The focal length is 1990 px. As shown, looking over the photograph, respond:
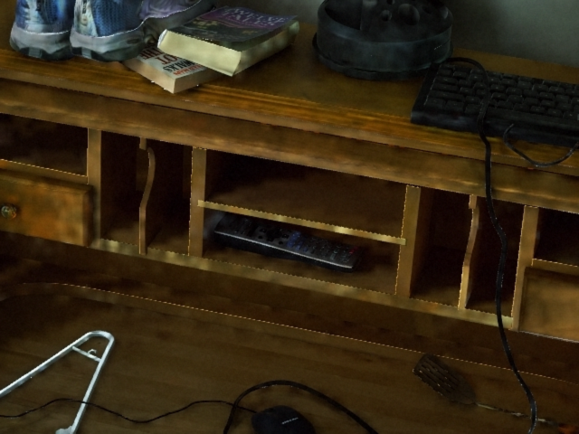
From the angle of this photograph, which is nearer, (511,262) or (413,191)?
(413,191)

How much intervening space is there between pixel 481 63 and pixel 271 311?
47.2 cm

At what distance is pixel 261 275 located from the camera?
2.53 m

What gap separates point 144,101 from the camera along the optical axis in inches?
95.33

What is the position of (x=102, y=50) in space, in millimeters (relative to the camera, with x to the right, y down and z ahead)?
(-221, -198, 2363)

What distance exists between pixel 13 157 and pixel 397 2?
54.0 cm

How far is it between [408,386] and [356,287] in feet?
0.59

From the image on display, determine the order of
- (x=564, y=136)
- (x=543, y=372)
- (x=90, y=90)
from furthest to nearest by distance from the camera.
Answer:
(x=543, y=372) → (x=90, y=90) → (x=564, y=136)

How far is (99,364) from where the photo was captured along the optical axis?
2.59 meters

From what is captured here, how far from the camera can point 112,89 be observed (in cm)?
242.6

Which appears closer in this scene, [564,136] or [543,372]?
[564,136]

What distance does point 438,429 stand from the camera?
8.257 feet

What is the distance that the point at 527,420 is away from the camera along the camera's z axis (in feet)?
8.34

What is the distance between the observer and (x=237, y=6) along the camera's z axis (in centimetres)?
262.2

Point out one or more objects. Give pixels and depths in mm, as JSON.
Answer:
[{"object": "white coat hanger", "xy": [87, 399], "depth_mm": 2522}, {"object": "slotted spatula", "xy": [452, 384], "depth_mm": 2579}, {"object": "wooden furniture", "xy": [371, 163], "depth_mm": 2343}, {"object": "small drawer", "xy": [30, 216], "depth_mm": 2560}, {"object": "thick paperback book", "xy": [221, 42], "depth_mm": 2363}]

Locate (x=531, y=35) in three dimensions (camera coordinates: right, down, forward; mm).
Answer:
(306, -229, 2524)

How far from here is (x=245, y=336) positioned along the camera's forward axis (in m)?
2.68

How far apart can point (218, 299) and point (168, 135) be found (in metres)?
0.39
